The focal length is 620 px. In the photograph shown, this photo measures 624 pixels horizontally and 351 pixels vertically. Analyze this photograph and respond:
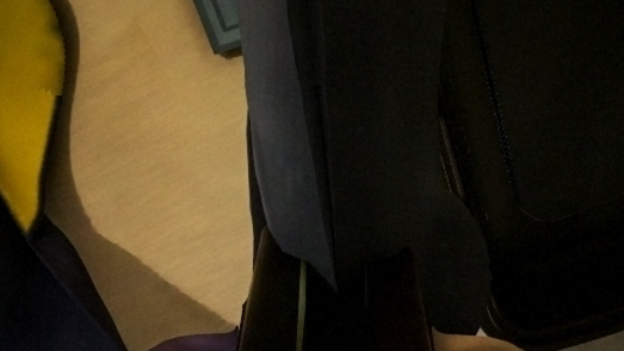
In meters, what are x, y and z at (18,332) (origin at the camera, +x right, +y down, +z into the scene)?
(-0.134, 0.072, 0.287)

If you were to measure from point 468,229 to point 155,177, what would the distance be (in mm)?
244

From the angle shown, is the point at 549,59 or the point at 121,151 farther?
the point at 121,151

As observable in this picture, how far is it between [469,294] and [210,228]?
247mm

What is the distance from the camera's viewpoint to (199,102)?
306 mm

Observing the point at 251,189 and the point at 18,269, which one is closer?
the point at 251,189

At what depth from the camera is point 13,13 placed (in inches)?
10.74

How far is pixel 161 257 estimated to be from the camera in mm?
336

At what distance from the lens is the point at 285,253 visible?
3.42 inches

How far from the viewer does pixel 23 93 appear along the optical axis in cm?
29.1

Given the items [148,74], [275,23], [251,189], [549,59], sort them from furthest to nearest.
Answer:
1. [148,74]
2. [549,59]
3. [251,189]
4. [275,23]

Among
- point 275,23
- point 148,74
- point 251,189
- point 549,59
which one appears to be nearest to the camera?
point 275,23

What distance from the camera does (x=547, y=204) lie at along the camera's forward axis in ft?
0.99

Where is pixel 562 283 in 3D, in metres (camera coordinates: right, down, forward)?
(0.125, 0.054, 0.305)

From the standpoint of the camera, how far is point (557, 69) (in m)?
0.28

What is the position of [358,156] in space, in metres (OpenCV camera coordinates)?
(0.006, -0.002, 0.076)

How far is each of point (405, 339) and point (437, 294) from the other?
3.1 centimetres

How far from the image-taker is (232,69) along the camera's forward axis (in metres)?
0.30

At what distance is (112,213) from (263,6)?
0.28 metres

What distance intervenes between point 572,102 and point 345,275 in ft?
0.77

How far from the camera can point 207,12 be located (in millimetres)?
283

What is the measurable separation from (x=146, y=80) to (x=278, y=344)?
0.825 feet

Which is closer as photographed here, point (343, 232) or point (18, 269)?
point (343, 232)
